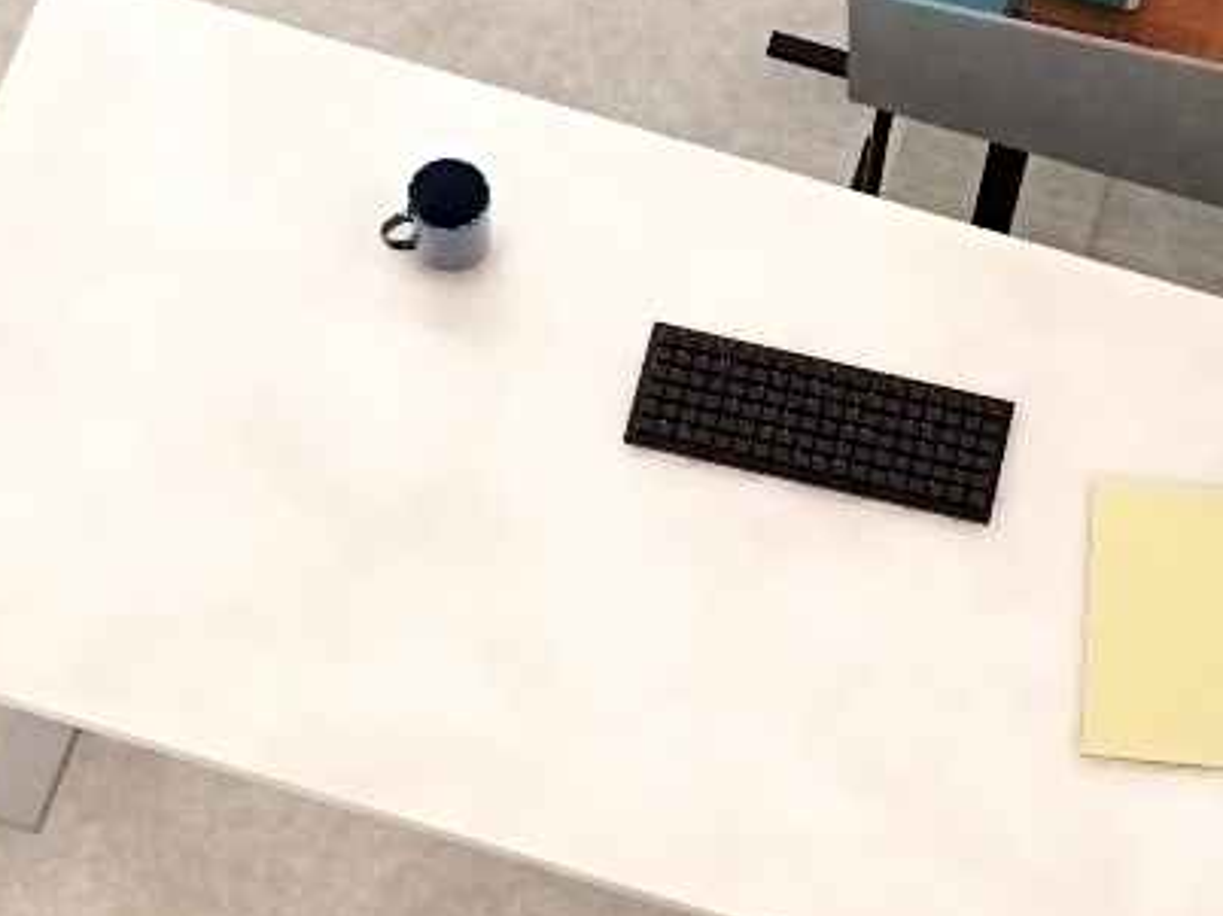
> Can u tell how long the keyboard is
0.36 m
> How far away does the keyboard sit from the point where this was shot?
3.21 m
